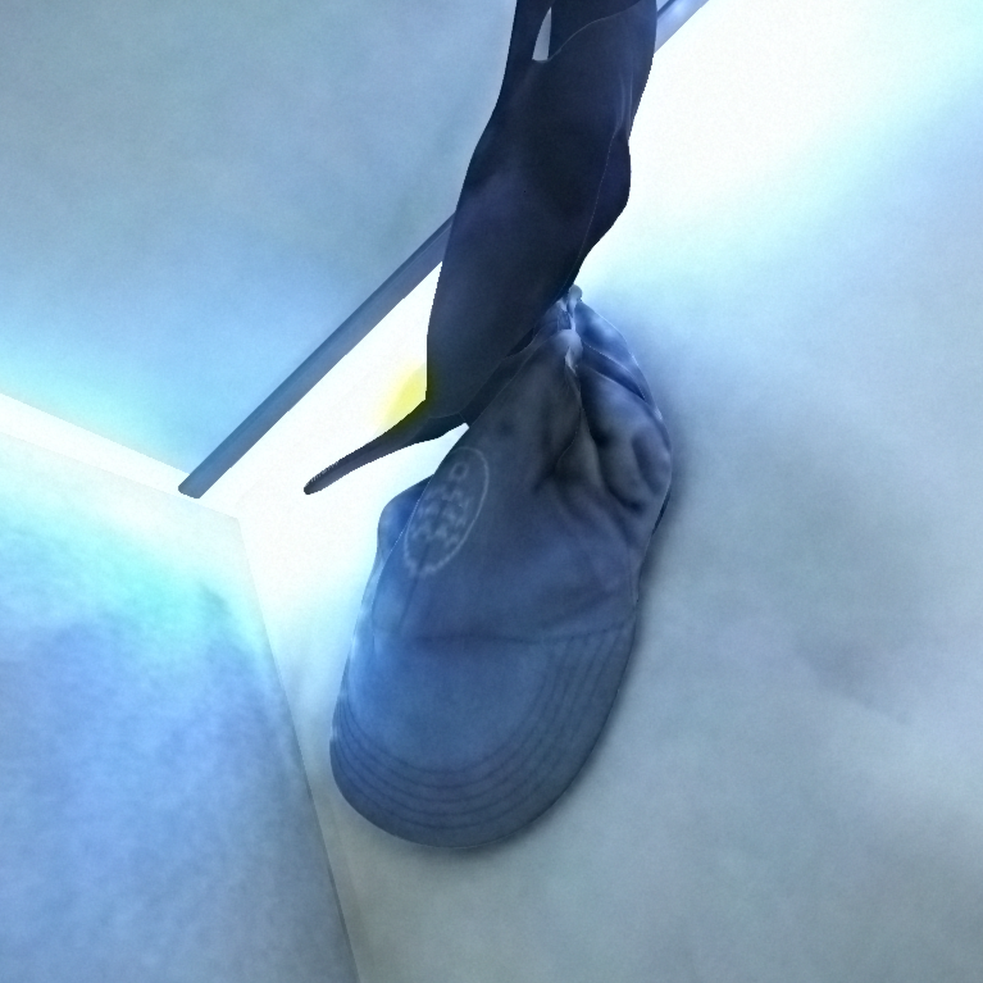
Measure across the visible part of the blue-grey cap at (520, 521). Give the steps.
Physical span ≈ 25.7 cm
Edge pixels: (440, 848), (579, 286)
Span in the image = sqrt((579 - 440)^2 + (848 - 286)^2) = 579 px
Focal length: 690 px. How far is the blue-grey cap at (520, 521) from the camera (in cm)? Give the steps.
Depth = focal length * physical span / span in the image = 690 * 25.7 / 579 = 30.6 cm
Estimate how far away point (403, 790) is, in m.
0.293
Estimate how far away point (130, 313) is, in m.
0.367
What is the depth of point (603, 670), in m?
0.288
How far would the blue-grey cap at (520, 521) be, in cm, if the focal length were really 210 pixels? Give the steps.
Depth = focal length * physical span / span in the image = 210 * 25.7 / 579 = 9.3 cm
